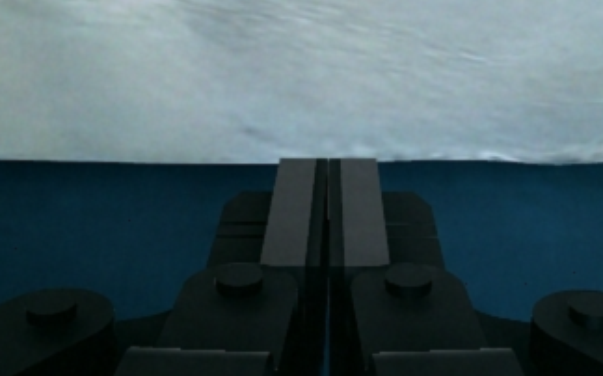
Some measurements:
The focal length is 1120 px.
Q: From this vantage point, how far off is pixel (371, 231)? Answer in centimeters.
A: 13
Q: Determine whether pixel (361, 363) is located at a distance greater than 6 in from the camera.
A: No.
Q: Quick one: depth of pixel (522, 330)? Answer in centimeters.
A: 12
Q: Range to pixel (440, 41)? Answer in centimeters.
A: 19
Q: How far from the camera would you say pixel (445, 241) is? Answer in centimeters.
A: 23
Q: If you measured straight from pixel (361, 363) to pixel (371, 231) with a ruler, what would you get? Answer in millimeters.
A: 29
